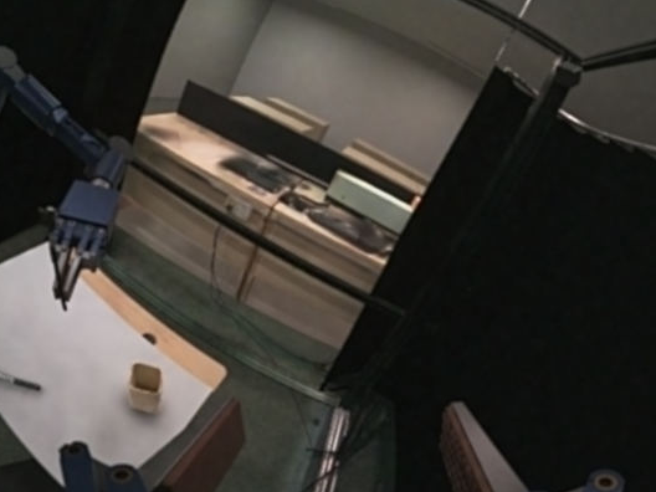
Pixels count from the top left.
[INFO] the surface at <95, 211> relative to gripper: left: 37.0 centimeters; up: 9.7 centimeters; forward: 21.7 centimeters
